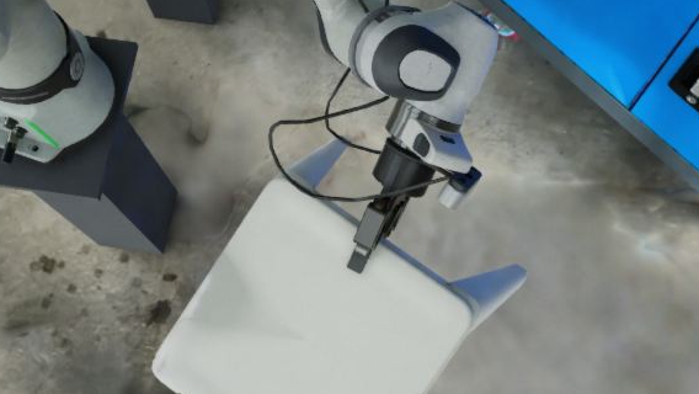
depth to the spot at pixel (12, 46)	86.2 cm
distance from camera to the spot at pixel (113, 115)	111.9 cm
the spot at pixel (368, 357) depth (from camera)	110.5 cm
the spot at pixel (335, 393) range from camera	111.2 cm
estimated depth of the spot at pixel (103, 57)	114.5 cm
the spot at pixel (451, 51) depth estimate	98.2 cm
